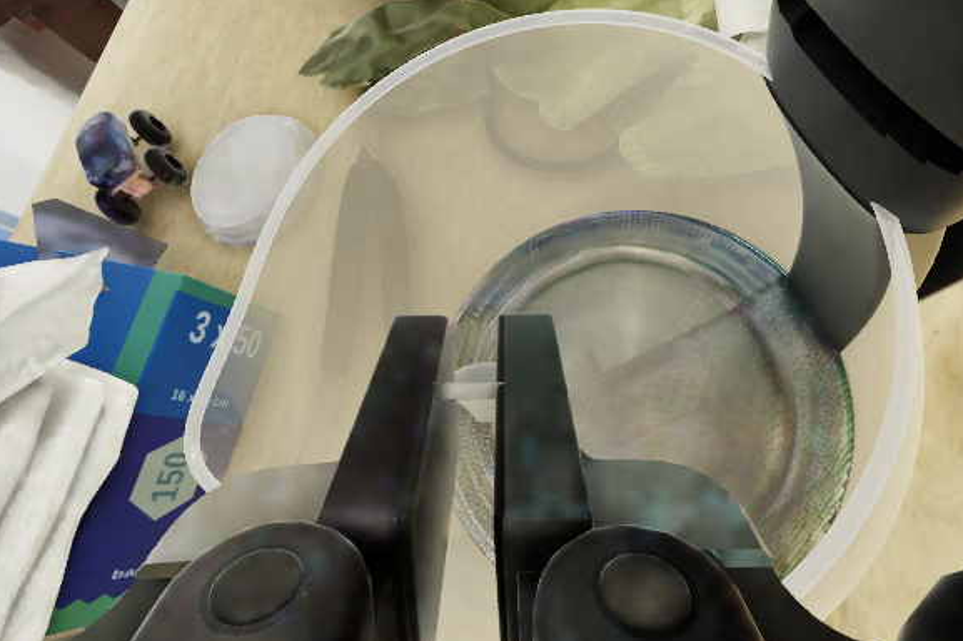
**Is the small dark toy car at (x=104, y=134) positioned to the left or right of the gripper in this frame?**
Left, as far as I can tell.

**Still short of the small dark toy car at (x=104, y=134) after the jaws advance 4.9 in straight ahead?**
Yep.

